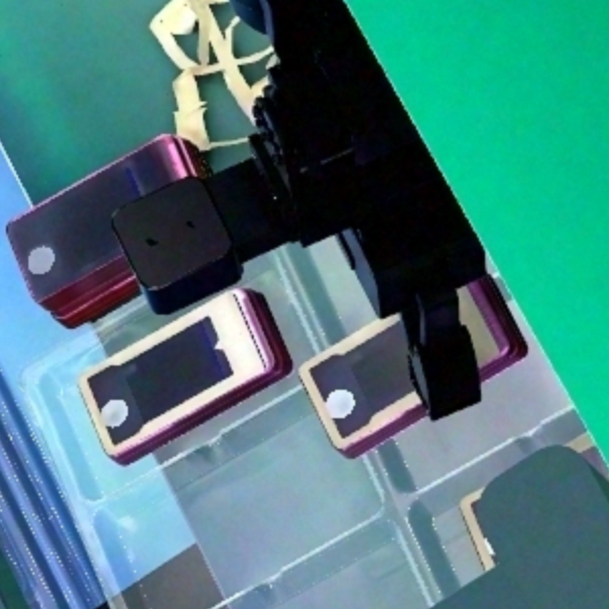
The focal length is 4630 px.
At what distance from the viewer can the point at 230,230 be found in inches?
81.66

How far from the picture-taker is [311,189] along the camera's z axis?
2.105 meters

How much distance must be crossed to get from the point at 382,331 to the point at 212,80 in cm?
23.2

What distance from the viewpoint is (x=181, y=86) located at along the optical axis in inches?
96.42

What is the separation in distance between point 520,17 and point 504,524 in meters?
0.569

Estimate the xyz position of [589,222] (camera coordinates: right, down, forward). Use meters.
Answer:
(0.110, -0.032, 1.788)

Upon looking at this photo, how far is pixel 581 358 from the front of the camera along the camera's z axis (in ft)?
5.807

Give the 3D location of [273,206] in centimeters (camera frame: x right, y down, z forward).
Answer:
(-1.4, -4.4, 207.8)

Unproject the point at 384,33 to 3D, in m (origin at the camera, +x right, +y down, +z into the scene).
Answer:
(0.032, -0.108, 1.852)

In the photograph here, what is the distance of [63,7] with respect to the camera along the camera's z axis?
250.1 centimetres

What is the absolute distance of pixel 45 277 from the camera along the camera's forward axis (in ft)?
7.853

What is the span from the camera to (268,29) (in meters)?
2.025

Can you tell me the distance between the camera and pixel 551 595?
4.189 feet

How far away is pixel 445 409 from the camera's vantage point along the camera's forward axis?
220.5cm

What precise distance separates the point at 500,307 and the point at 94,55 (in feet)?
1.081

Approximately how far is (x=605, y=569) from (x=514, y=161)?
1.812 feet

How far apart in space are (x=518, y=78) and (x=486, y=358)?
1.459 feet
